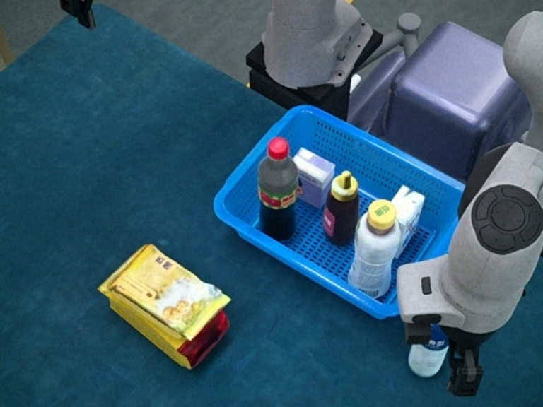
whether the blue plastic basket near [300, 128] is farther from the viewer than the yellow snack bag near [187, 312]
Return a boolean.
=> true
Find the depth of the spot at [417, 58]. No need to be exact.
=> 1.7 metres
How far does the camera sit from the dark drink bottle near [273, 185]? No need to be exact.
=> 1.3 metres
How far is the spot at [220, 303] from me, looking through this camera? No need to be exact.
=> 1.3 metres
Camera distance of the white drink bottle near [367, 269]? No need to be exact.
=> 1.4 metres
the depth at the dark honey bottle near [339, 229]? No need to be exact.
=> 1.4 metres
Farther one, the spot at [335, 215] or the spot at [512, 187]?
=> the spot at [335, 215]
